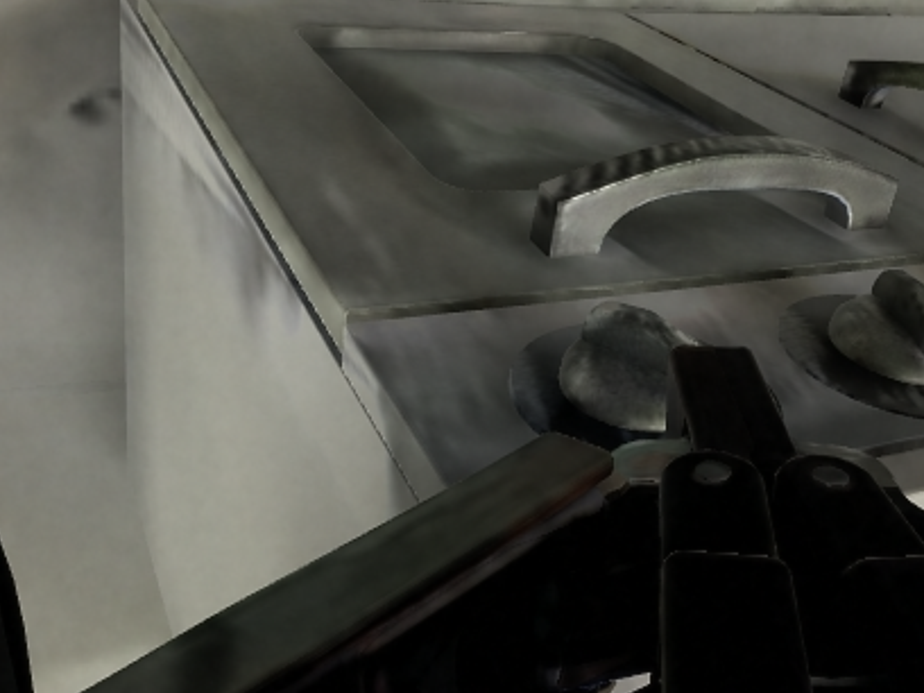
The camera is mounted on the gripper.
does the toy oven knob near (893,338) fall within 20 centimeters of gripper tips Yes
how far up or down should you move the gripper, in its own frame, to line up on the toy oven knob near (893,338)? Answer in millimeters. 27 millimeters down
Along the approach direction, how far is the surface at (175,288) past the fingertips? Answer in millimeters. 269 millimeters
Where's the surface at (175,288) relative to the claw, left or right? Left
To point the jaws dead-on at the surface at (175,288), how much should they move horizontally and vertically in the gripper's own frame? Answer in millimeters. 171 millimeters left / 81 millimeters down
